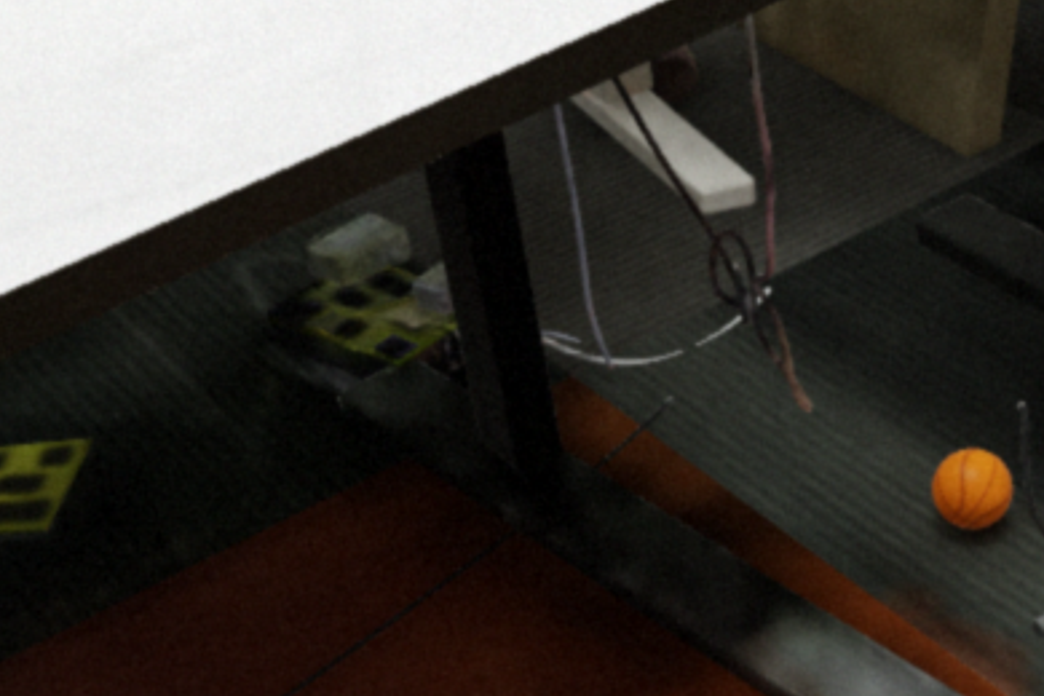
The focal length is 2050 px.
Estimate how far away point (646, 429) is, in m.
1.724
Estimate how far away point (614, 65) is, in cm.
89.7
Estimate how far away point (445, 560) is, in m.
1.600
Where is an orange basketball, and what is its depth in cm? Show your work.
Pixel: (986, 483)
Edge pixels: (931, 489), (1011, 489)
Size in the image = 1011 − 931 = 80 px
Real size ≈ 6.1 cm
Depth = focal length × real size ÷ size in the image = 2050 × 6.1 ÷ 80 = 156.3 cm
